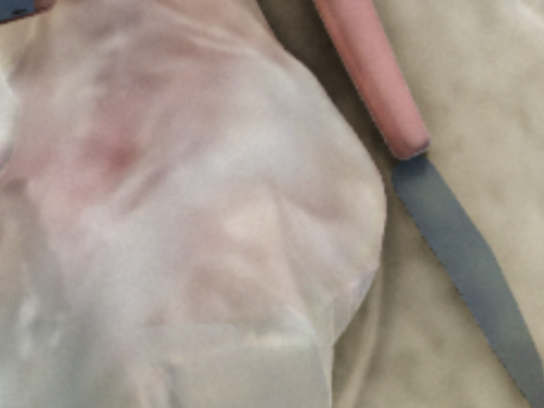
viewer distance to the pink-handled knife at 454,254: 949 millimeters.
sensor-to-point at 308,215 distance: 915 millimeters.
the point at 113,266 to the pink-handled knife at 454,254 straight line: 112 millimeters.
the point at 115,175 range from camera: 902 millimeters.
distance the point at 108,3 to the point at 308,215: 81 millimeters.
the point at 113,266 distance from lens: 890 millimeters.
